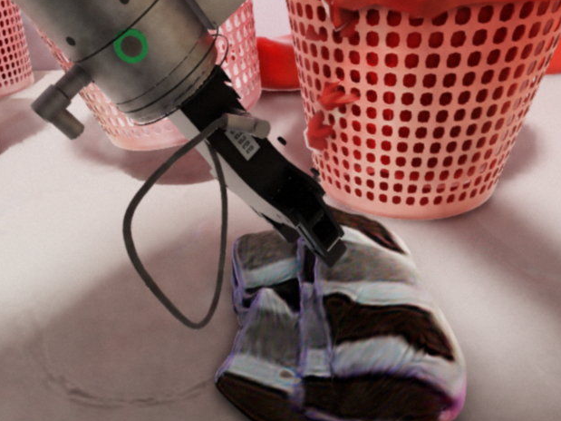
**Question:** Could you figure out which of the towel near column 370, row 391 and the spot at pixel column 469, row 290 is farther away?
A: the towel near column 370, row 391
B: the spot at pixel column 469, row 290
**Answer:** B

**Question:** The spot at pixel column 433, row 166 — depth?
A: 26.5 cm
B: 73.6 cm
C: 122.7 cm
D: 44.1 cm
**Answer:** D

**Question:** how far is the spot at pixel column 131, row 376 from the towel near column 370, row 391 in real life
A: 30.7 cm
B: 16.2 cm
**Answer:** B

